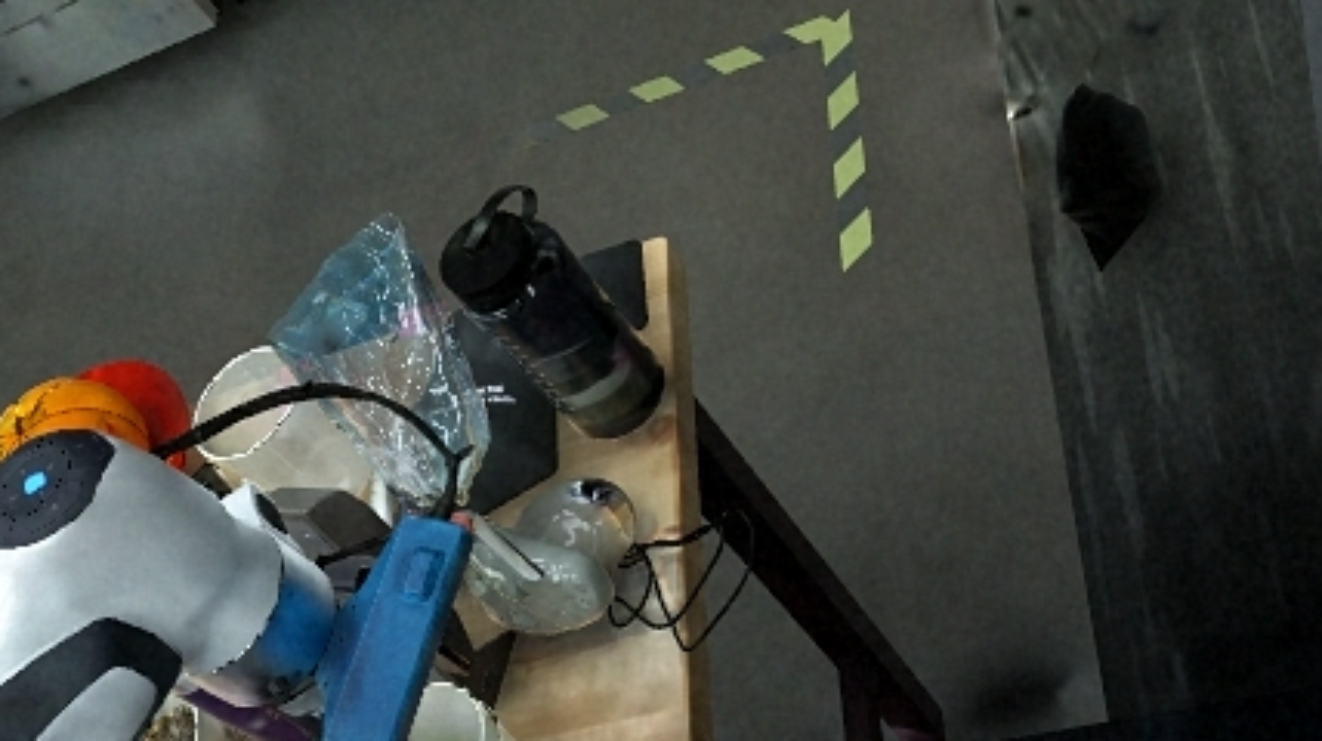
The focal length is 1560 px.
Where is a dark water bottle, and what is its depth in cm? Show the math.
Pixel: (566, 356)
Edges: (507, 354), (598, 287)
Span in pixels = √((598 - 507)² + (354 - 287)²) = 113 px
Real span ≈ 7.7 cm
Depth = focal length × real span / span in pixels = 1560 × 7.7 / 113 = 106.3 cm
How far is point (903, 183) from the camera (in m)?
2.446
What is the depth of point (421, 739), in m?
1.018
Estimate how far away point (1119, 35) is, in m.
2.379
